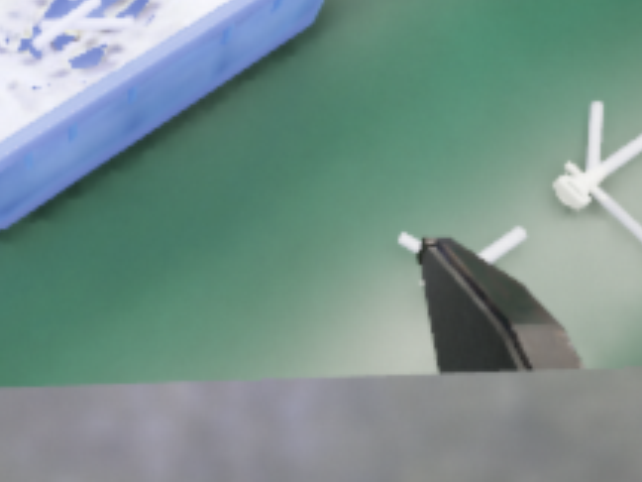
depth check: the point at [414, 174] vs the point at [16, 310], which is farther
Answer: Looks like the point at [414, 174].
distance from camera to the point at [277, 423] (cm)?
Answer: Somewhere near 2.2 cm.
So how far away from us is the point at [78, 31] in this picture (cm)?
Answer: Maybe 29.7 cm.
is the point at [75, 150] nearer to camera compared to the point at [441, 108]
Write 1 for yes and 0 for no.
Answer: 1
